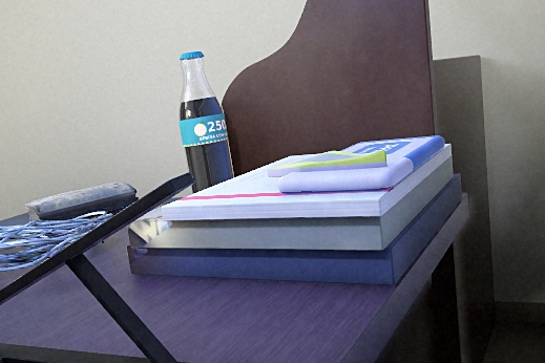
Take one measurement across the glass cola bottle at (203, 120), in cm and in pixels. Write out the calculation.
Physical span ≈ 5.3 cm
Edges: (179, 125), (224, 117)
Span in the image = sqrt((224 - 179)^2 + (125 - 117)^2) = 46 px
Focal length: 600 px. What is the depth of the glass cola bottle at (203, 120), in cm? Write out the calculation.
Distance = focal length * physical span / span in the image = 600 * 5.3 / 46 = 69.1 cm
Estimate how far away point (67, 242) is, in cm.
58.4
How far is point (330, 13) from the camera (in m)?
0.66
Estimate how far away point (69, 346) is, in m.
0.38
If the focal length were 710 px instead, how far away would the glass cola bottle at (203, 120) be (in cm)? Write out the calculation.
Distance = focal length * physical span / span in the image = 710 * 5.3 / 46 = 81.8 cm
